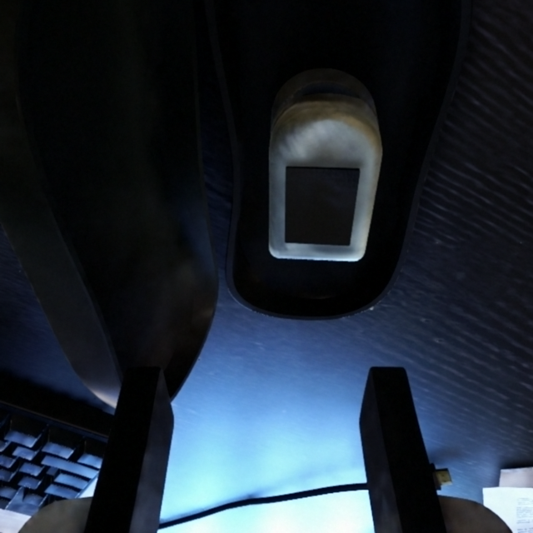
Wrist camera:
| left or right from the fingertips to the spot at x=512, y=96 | Right. |
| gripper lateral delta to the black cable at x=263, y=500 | Left 0.1 inches. |
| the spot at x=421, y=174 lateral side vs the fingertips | Right. |
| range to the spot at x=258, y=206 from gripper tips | 4.3 inches. |
